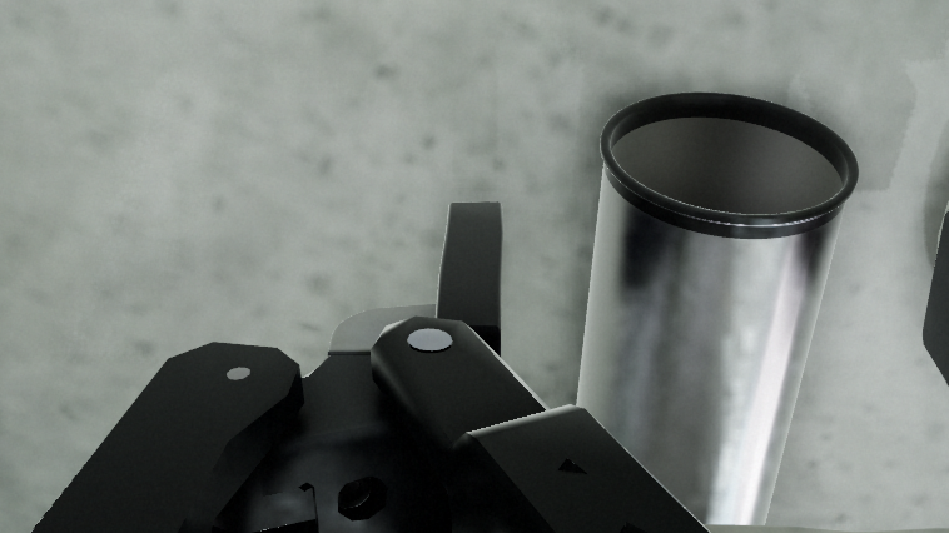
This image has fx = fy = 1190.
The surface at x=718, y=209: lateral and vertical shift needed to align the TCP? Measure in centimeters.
0.3 right, 0.3 up
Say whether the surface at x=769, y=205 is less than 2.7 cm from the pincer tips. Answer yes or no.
Yes
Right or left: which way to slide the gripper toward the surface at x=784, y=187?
right
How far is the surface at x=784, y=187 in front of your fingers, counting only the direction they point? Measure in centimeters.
0.5
